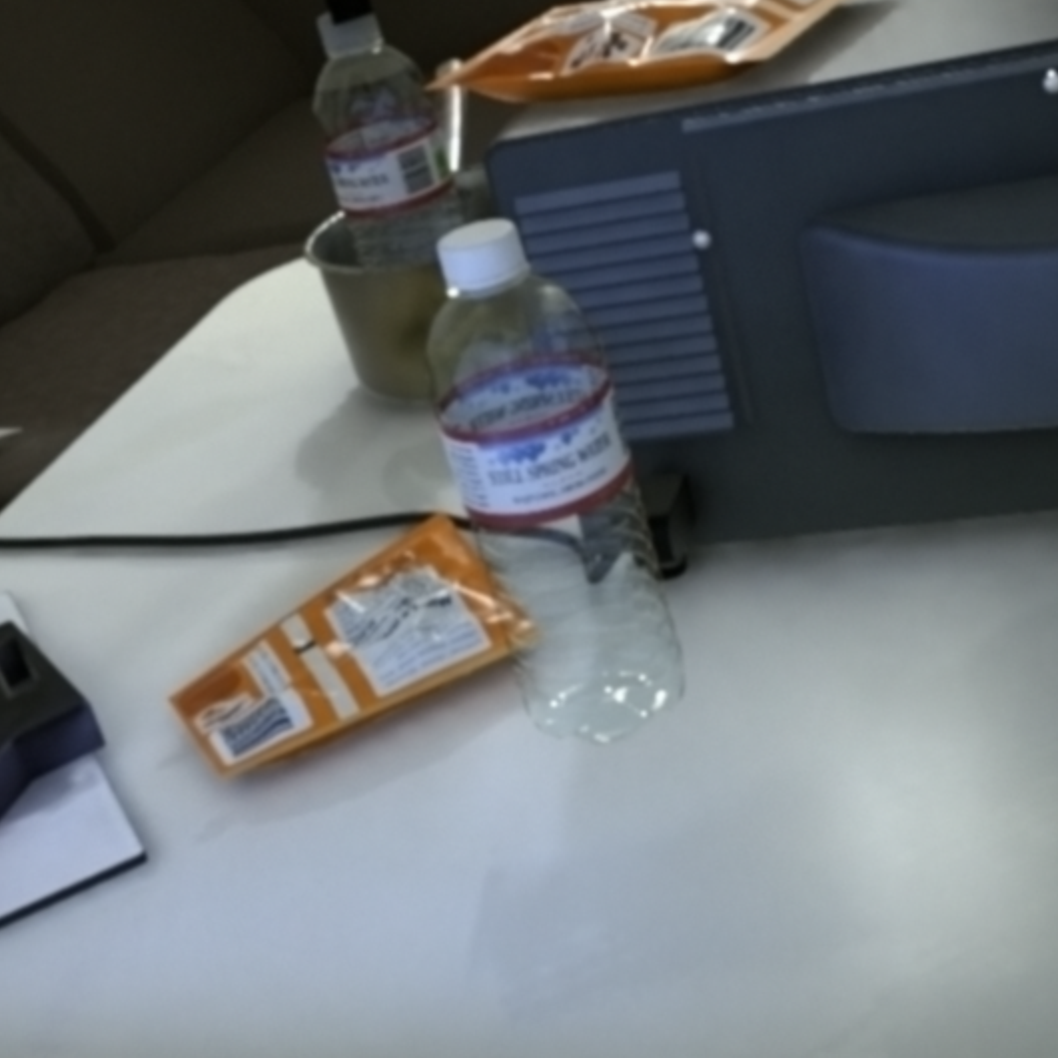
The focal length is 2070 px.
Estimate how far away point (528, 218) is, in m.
0.79
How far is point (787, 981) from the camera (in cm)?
63.4
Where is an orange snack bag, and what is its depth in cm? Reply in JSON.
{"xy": [332, 639], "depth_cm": 86.3}
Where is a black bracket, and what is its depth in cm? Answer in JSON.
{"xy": [32, 723], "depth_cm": 85.3}
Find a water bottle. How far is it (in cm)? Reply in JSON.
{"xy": [585, 526], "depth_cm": 73.1}
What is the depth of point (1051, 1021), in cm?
58.9
